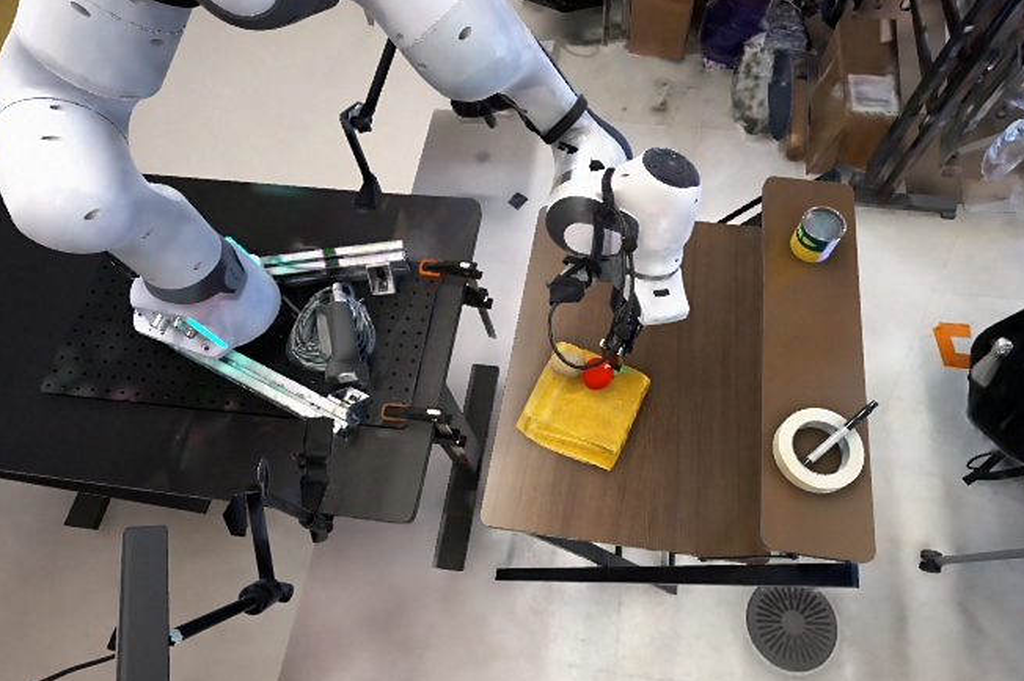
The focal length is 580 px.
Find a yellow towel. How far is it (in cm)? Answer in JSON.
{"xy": [561, 405], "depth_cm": 95.1}
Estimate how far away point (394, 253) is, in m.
0.96
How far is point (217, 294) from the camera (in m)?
0.82
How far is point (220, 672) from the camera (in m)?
1.48
